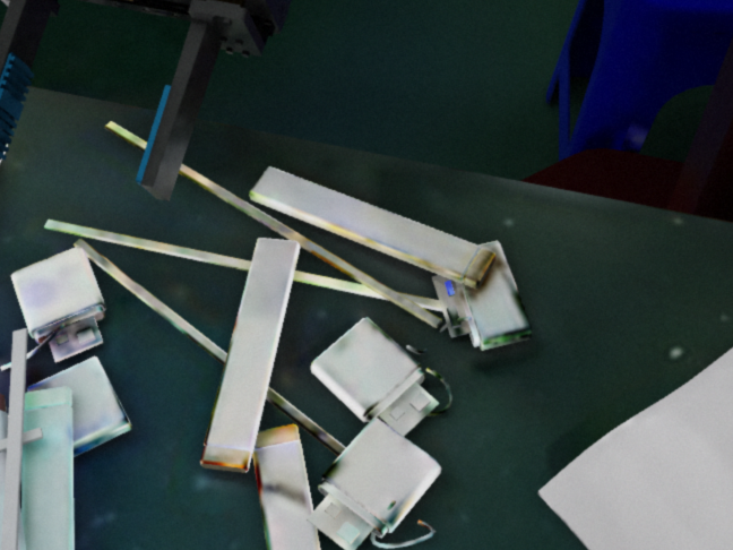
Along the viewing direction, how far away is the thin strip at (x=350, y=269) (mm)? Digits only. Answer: 538
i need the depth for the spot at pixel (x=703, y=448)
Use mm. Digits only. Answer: 479
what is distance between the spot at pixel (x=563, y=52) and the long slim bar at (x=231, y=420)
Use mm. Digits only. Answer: 1151
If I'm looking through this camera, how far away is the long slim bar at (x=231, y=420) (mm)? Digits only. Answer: 482
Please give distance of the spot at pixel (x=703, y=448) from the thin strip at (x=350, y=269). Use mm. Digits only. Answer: 201
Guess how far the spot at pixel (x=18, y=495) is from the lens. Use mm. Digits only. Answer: 453
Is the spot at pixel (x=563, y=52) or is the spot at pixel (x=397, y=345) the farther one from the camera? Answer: spot at pixel (x=563, y=52)
